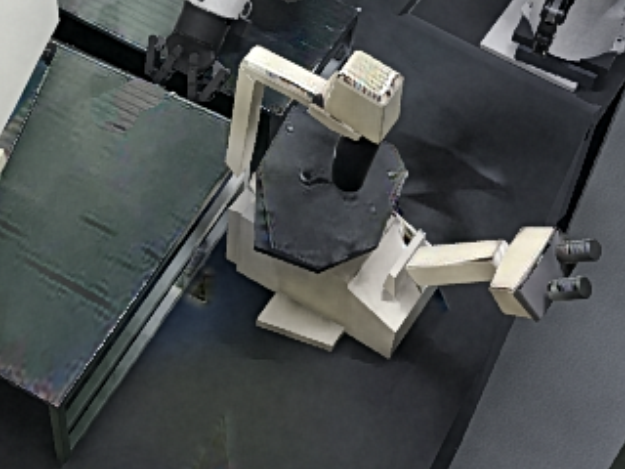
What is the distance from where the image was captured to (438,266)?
1883 mm

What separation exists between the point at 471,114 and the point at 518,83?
112 millimetres

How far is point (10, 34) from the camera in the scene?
1.856 meters

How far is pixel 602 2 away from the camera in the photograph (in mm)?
2276

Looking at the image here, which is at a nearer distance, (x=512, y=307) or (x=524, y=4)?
(x=512, y=307)

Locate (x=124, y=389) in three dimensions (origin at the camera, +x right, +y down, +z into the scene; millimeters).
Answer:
(-266, 219, 1942)

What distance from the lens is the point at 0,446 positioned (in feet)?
6.151

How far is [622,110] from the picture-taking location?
3305mm

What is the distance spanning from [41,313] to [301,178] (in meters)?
0.409

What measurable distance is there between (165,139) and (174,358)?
315 millimetres

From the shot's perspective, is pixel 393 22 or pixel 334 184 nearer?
pixel 334 184

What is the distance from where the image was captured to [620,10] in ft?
7.591

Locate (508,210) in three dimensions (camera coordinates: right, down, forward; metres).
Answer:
(0.306, -0.038, 2.184)

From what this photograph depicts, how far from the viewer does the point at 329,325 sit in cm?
201.3

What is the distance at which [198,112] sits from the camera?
79.85 inches

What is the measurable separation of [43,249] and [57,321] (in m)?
0.118

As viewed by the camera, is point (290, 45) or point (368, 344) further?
point (290, 45)
